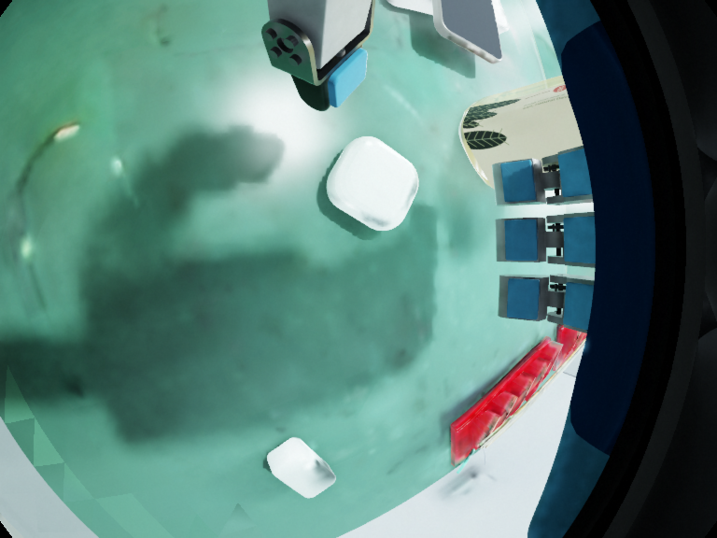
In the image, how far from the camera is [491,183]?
0.757 feet

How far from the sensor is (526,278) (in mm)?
149

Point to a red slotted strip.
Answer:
(466, 437)

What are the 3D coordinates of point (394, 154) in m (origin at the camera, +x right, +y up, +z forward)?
(0.021, 0.068, 0.170)

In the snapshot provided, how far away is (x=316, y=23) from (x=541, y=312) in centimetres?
16.7

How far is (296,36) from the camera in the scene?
6.4 cm

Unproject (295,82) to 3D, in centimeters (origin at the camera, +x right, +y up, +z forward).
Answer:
(-2.4, 7.1, 9.9)

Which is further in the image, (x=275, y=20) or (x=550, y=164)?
(x=550, y=164)

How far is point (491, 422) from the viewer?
0.25m

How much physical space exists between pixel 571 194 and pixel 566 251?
0.03 m

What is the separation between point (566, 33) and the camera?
0.009m

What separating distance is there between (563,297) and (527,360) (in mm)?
218

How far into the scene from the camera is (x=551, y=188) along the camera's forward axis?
138 millimetres

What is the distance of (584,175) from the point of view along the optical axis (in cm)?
10.9

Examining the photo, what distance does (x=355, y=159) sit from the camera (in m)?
0.16

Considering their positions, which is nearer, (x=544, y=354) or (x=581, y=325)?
(x=581, y=325)

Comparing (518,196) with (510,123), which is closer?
(518,196)

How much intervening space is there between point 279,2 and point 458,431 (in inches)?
13.44

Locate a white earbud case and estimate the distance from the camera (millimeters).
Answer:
[379,173], 166 millimeters
